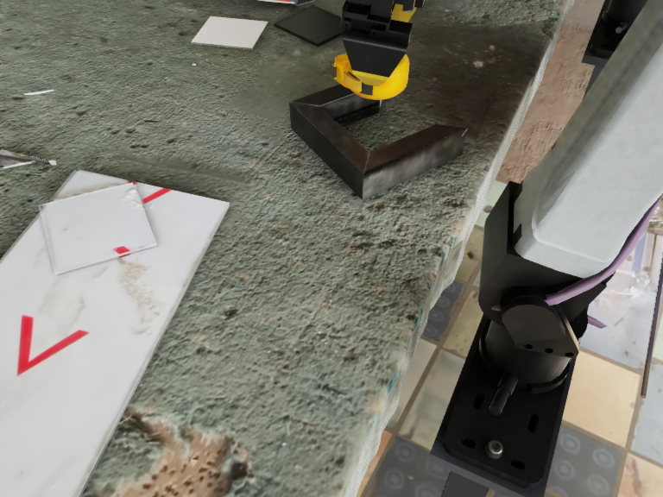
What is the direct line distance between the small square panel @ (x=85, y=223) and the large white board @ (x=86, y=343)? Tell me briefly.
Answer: About 13.6 cm apart.
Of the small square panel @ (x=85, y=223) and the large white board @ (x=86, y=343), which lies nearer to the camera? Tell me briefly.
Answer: The large white board, by the look of it.
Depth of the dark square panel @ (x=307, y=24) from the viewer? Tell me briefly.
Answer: 84.1 cm, roughly.
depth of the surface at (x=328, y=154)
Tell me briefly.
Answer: 61.6 cm.
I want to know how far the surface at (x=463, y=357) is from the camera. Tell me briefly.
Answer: The depth is 138.7 cm.
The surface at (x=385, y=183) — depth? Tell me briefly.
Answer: 59.5 cm, roughly.
